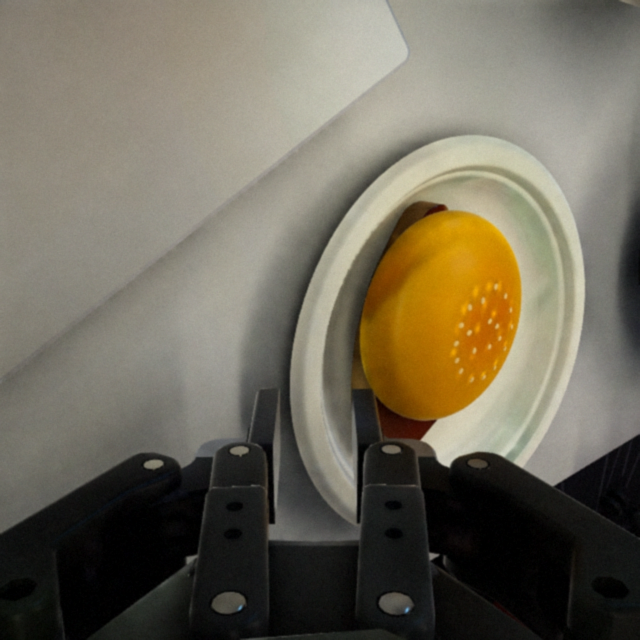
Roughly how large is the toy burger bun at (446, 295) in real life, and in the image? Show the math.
Real span ≈ 7.2 cm
Opposite edges: (406, 417), (474, 214)
Apparent span = √((474 - 406)² + (417 - 214)²) = 214 px
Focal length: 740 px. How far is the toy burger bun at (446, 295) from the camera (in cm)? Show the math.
Distance from the camera = focal length · real span / apparent span = 740 · 7.2 / 214 = 24.9 cm
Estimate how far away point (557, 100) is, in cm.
29.9
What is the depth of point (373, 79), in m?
0.180
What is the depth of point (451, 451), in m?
0.306
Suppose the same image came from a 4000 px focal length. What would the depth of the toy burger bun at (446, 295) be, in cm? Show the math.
Distance from the camera = focal length · real span / apparent span = 4000 · 7.2 / 214 = 134.6 cm
